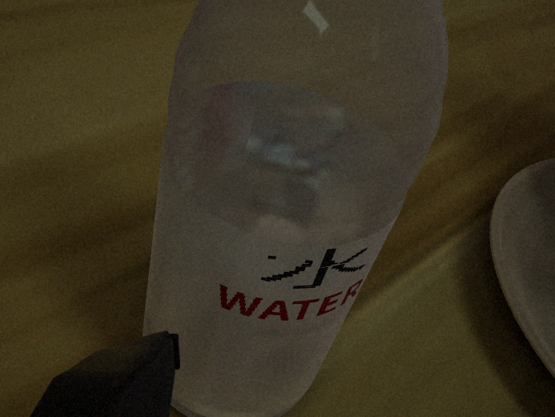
> What distance is there between the bottle @ [347, 58] and the spot at pixel [431, 408]?
14.9 centimetres
> What distance is there between the spot at pixel [130, 3] and the spot at pixel [448, 320]?
26.7 centimetres
> What distance is there between the spot at pixel [496, 324] and the spot at pixel [503, 284]?
2.3 centimetres
> What distance is there between the spot at pixel [505, 75] and the spot at pixel [106, 176]?
28.8 centimetres
